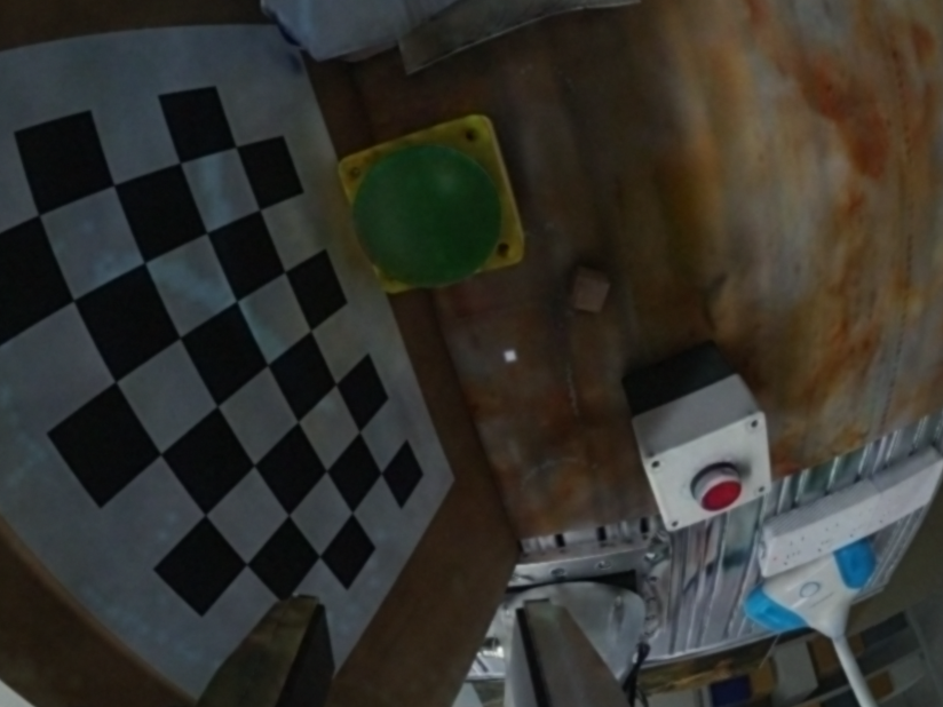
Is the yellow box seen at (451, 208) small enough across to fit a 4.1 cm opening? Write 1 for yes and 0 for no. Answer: 0
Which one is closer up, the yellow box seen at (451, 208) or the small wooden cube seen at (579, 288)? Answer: The yellow box
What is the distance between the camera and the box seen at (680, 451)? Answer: Roughly 21.1 cm
